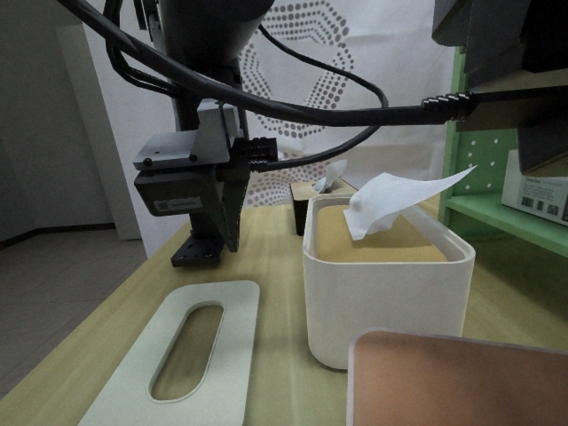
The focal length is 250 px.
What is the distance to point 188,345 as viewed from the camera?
0.22m

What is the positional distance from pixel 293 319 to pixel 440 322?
4.94 inches

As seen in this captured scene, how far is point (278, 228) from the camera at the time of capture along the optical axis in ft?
1.55

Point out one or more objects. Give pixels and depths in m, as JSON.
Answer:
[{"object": "tissue box", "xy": [351, 361], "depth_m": 0.093}, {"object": "box lid", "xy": [234, 356], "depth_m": 0.197}, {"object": "white tissue", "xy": [336, 167], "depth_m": 0.431}]

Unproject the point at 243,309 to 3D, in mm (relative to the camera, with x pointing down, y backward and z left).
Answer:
(98, -251, 41)

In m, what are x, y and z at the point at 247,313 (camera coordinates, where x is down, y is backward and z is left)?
(0.099, -0.244, 0.036)

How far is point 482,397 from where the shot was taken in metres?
0.08

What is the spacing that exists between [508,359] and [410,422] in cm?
4.7

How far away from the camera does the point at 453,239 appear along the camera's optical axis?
0.18 metres

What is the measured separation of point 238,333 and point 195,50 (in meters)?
0.22

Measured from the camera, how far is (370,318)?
6.42 inches

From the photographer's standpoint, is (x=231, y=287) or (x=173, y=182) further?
(x=231, y=287)

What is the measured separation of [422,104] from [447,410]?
9.2 centimetres

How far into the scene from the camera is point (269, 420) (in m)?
0.15

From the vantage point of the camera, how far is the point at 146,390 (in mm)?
175

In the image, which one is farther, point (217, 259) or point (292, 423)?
point (217, 259)

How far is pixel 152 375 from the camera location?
0.609 feet
